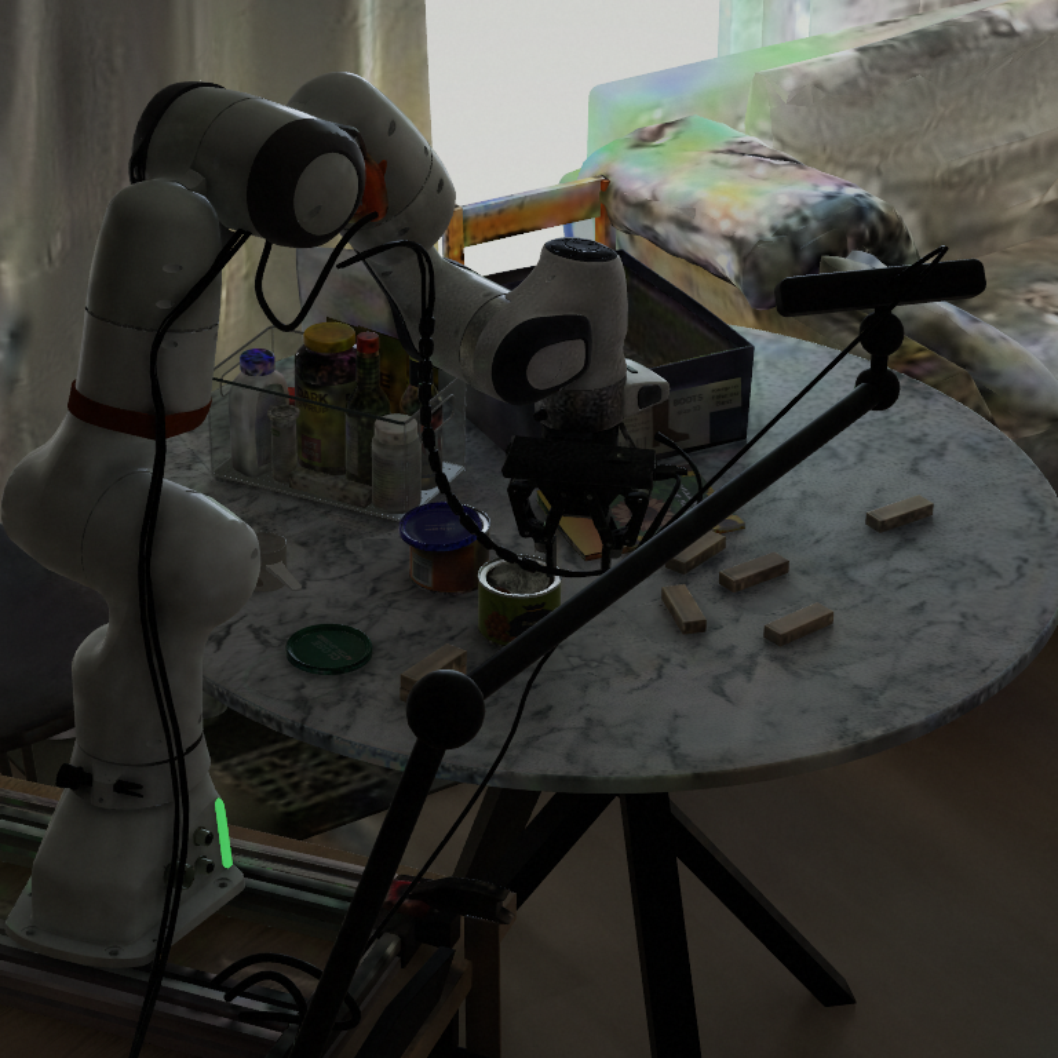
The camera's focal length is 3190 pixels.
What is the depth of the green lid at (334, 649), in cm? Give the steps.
Physical size ≈ 8.8 cm
Edge pixels: (285, 649), (373, 649)
Size in the image = 373 - 285 = 88 px
Depth = focal length × physical size / size in the image = 3190 × 8.8 / 88 = 319.0 cm
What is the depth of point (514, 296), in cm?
291.7
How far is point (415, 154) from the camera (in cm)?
270.9
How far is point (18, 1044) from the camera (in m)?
2.698
